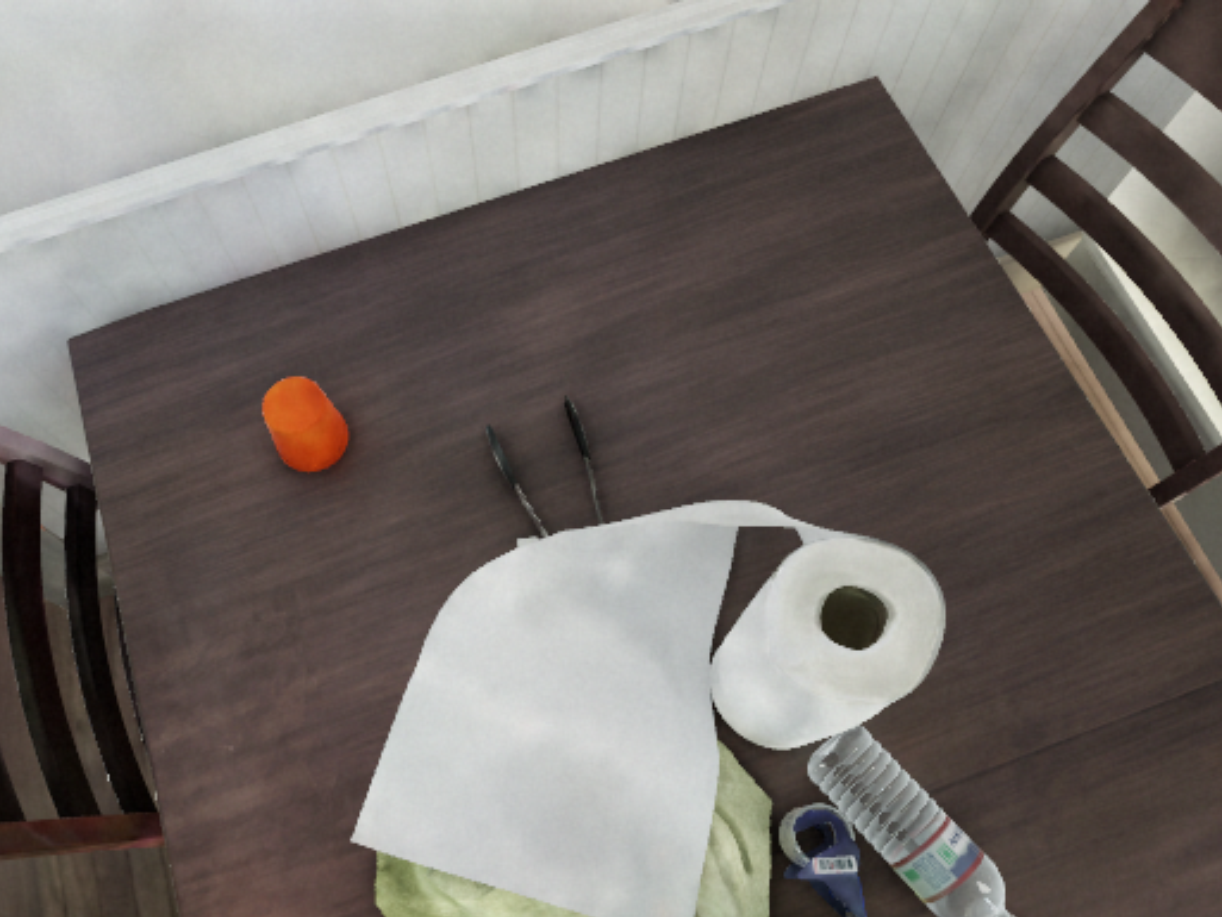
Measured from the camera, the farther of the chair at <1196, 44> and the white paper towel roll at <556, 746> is the chair.
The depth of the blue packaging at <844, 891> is 799 millimeters.
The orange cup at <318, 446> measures 73 millimeters across.
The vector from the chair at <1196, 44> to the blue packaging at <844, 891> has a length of 878 millimeters.
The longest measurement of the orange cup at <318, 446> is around 105 millimeters.
